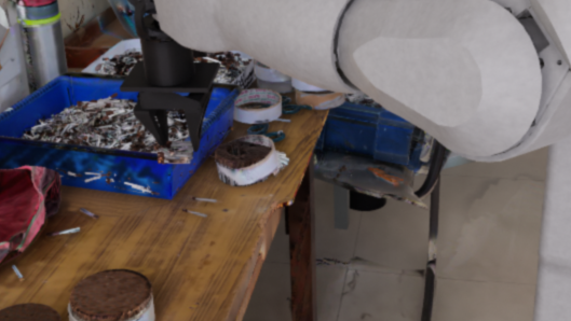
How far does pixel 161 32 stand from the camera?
85.9 cm

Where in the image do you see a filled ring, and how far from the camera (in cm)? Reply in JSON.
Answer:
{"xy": [130, 317], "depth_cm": 79.6}

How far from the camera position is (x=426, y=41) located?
53.4 centimetres

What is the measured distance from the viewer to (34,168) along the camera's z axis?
997 millimetres

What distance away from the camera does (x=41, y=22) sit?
49.77 inches

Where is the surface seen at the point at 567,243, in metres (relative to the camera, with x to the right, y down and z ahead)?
(0.246, 0.072, 0.745)

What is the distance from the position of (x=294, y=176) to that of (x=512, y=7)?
0.625 metres

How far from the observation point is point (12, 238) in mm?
920

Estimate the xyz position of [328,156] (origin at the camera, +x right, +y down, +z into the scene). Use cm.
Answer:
(9.2, -0.9, 178.0)

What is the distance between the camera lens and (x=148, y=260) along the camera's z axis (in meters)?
0.939

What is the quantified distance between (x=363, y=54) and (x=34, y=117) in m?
0.780

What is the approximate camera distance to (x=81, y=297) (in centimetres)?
81.1

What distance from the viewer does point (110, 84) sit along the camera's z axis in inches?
50.92

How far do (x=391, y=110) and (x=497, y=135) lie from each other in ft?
0.307

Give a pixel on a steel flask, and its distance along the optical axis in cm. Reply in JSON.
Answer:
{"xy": [50, 51], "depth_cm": 129.0}

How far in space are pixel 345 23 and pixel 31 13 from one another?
794 millimetres
